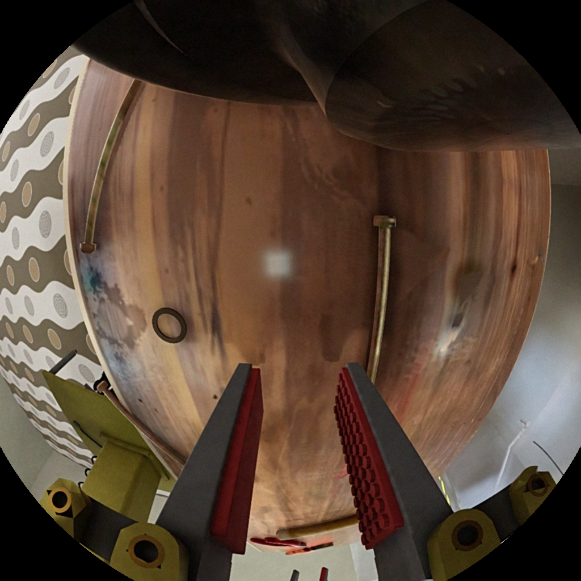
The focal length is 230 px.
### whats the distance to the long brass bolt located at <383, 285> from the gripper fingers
Roughly 5.3 centimetres.

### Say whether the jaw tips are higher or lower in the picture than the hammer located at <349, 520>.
Higher.

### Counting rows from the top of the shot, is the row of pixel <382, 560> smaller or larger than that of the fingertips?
Larger.

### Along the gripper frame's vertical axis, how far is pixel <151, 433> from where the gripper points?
7.3 centimetres down.

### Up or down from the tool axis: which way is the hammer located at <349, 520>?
Down.

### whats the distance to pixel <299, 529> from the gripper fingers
Roughly 34.8 centimetres.

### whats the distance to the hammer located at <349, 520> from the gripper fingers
Roughly 32.1 centimetres.

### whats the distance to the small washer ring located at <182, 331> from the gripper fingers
Roughly 5.7 centimetres.

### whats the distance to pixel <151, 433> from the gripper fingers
Roughly 12.8 centimetres.

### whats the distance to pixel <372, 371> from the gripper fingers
Roughly 4.4 centimetres.

